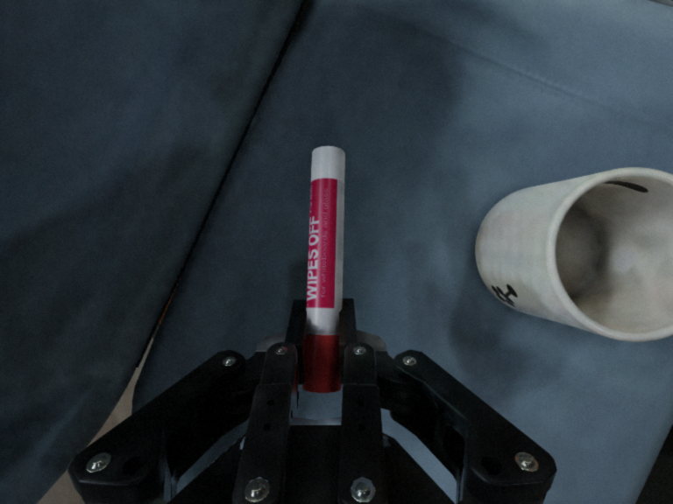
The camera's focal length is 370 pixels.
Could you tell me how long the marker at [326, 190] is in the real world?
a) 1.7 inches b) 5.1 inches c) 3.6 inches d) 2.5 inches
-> c)
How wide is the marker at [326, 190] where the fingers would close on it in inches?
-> 0.7 inches.
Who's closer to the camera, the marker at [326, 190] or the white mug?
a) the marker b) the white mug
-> a)
